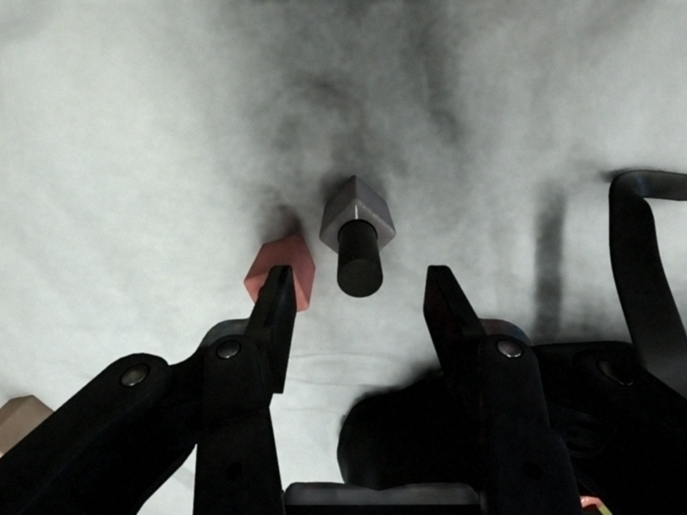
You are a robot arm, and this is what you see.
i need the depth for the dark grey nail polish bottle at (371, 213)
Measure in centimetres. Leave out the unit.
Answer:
14.4
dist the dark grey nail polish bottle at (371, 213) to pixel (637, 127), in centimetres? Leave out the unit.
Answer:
14.9
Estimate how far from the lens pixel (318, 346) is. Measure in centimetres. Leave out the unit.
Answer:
23.6
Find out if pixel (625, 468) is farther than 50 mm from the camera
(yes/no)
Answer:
yes
